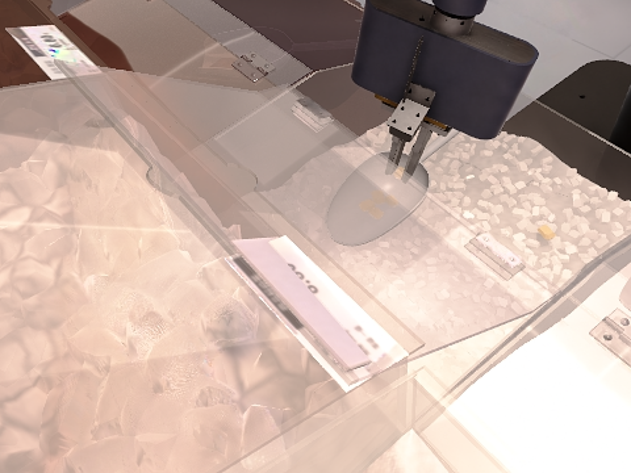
pixel (409, 41) distance from viewpoint:
53.9 centimetres
pixel (514, 55) depth (from camera):
51.5 centimetres
pixel (513, 255) vs pixel (275, 309) nearer:
pixel (275, 309)
pixel (26, 40) camera distance:
49.7 centimetres
pixel (413, 26) depth estimate:
52.8 centimetres
pixel (513, 255) ↔ pixel (26, 40) distance:
44.0 centimetres
spatial distance pixel (413, 26) to pixel (409, 41):
1.4 centimetres
